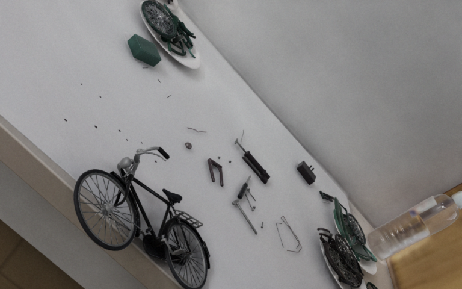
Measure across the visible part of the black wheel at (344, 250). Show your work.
Actual size ≈ 6.6 cm
Edge pixels: (336, 233), (355, 271)
Size in pixels = √((355 - 336)² + (271 - 233)²) = 42 px
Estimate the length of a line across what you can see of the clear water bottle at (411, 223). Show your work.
Actual size ≈ 6.6 cm
Edge pixels: (405, 211), (421, 240)
Size in pixels = √((421 - 405)² + (240 - 211)²) = 33 px
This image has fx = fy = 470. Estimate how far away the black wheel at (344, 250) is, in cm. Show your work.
Depth = focal length · actual size / size in pixels = 470 · 6.6 / 42 = 73.9 cm
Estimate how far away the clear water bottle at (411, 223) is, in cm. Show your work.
Depth = focal length · actual size / size in pixels = 470 · 6.6 / 33 = 94.0 cm
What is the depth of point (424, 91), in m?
0.964
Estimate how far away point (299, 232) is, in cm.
74.2
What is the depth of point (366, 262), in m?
0.897
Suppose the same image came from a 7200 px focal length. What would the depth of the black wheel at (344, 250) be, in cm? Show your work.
Depth = focal length · actual size / size in pixels = 7200 · 6.6 / 42 = 1131.4 cm
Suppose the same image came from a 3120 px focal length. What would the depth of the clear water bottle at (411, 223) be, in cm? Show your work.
Depth = focal length · actual size / size in pixels = 3120 · 6.6 / 33 = 624.0 cm
